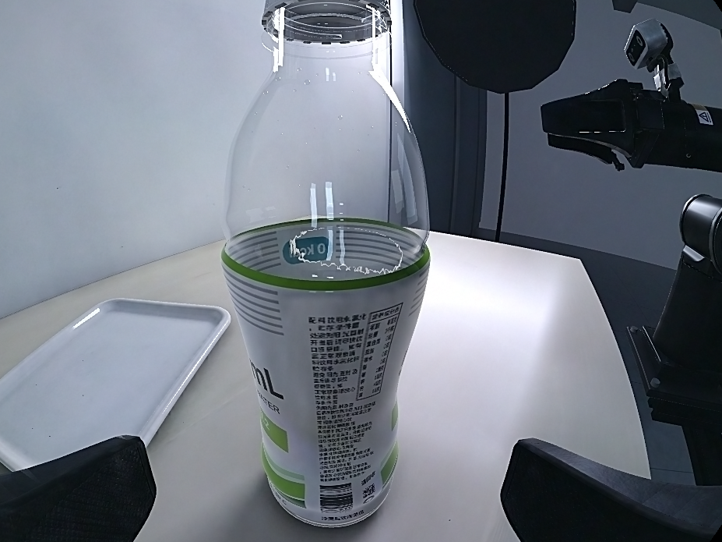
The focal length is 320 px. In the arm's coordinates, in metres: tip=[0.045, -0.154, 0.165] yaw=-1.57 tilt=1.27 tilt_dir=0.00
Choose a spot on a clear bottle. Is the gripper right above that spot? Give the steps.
Clear bottle: pixel (346, 168)
Where the gripper would land: below the picture
Error right in the picture ≈ 0.005 m
Error up in the picture ≈ 0.029 m
Picture right, in the arm's axes = (cos(yaw), sin(yaw)) = (cos(-1.57), sin(-1.57)) = (0.001, -1.000)
Picture up, in the arm's axes = (-sin(yaw), cos(yaw)) = (1.000, 0.001)
Move = error right · picture right + error up · picture up = 0.005 · (0.001, -1.000) + 0.029 · (1.000, 0.001) = (0.029, -0.005) m
New position = tip + move = (0.045, -0.154) + (0.029, -0.005) = (0.074, -0.159) m
Distance to move = √(0.029² + (-0.005)²) = 0.029 m
Lined up (within 0.02 m)? 0.029 ≥ 0.02, so no
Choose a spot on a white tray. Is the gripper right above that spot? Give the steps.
White tray: pixel (133, 362)
Where the gripper would land: below the picture
Error right in the picture ≈ -0.182 m
Error up in the picture ≈ 0.155 m
Picture right, in the arm's axes = (cos(yaw), sin(yaw)) = (cos(-1.57), sin(-1.57)) = (0.001, -1.000)
Picture up, in the arm's axes = (-sin(yaw), cos(yaw)) = (1.000, 0.001)
Move = error right · picture right + error up · picture up = -0.182 · (0.001, -1.000) + 0.155 · (1.000, 0.001) = (0.155, 0.182) m
New position = tip + move = (0.045, -0.154) + (0.155, 0.182) = (0.200, 0.028) m
Distance to move = √(0.155² + 0.182²) = 0.239 m
Lined up (within 0.02 m)? 0.239 ≥ 0.02, so no
